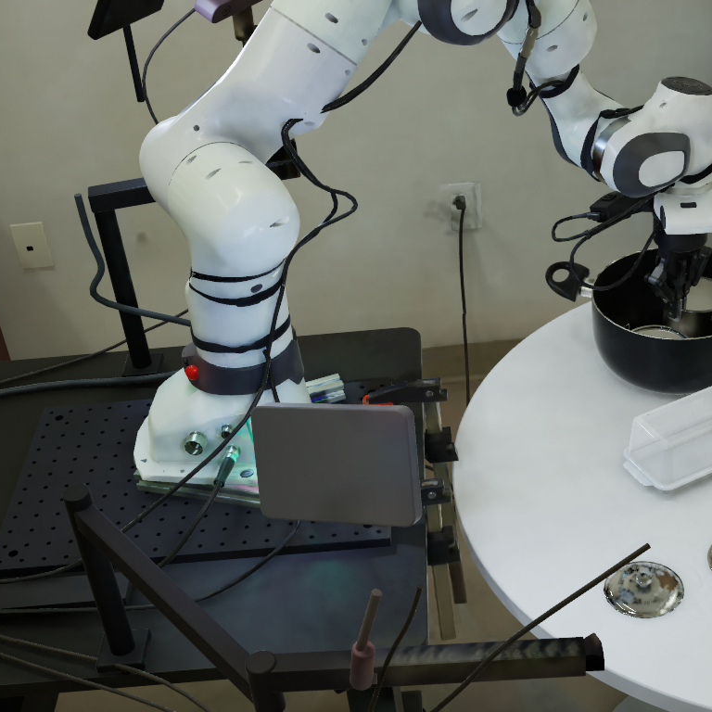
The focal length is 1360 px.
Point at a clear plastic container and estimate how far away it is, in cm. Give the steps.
Position in the image: (687, 430)
Edges: (676, 400), (704, 469)
Size in pixels = √((704 - 676)² + (469 - 400)²) = 74 px
Real size ≈ 9.6 cm
Distance from the camera = focal length · real size / size in pixels = 1360 · 9.6 / 74 = 176.4 cm
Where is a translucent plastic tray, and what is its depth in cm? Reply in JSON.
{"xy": [692, 479], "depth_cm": 171.0}
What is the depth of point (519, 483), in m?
1.76
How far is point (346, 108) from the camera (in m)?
2.81
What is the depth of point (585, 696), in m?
2.40
